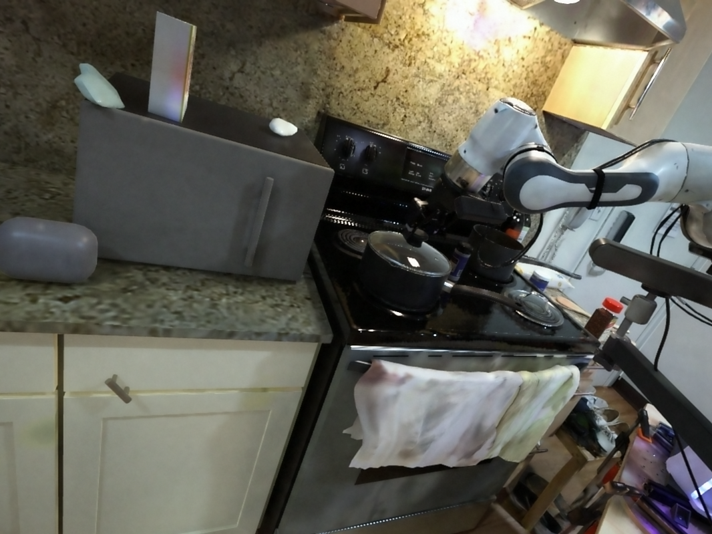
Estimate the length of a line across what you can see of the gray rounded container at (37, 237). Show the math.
Real size ~ 10.0 cm
Edge pixels: (42, 280), (47, 220)
Size in the image = sqrt((47 - 42)**2 + (280 - 220)**2) = 60 px
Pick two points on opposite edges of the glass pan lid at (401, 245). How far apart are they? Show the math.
Real size ~ 20.5 cm
Edge pixels: (368, 235), (449, 261)
Size in the image = sqrt((449 - 368)**2 + (261 - 235)**2) = 85 px
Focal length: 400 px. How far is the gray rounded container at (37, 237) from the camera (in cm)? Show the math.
Depth = focal length * real size / size in the image = 400 * 10.0 / 60 = 66.7 cm
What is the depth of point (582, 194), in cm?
67.8
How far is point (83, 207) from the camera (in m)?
0.707
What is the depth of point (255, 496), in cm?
103.4
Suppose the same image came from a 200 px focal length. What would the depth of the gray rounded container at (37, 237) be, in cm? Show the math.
Depth = focal length * real size / size in the image = 200 * 10.0 / 60 = 33.3 cm
